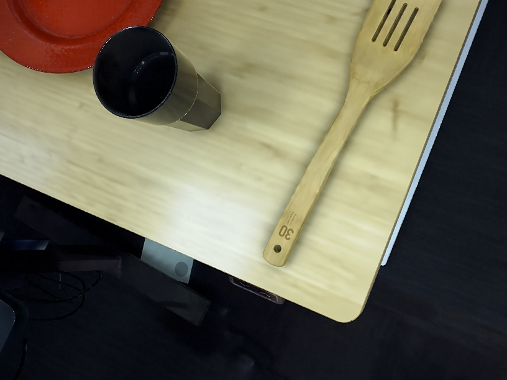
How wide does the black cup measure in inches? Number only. 2.9
